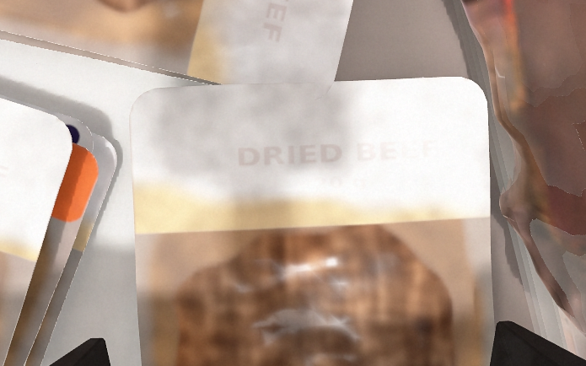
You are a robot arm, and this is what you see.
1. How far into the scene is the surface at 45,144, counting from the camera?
11.9cm
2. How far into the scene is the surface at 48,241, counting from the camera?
13.5cm
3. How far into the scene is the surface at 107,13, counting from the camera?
11.8cm
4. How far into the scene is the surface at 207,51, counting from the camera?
11.9cm
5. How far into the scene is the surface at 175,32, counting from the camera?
11.9cm
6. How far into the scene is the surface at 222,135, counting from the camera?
12.1cm
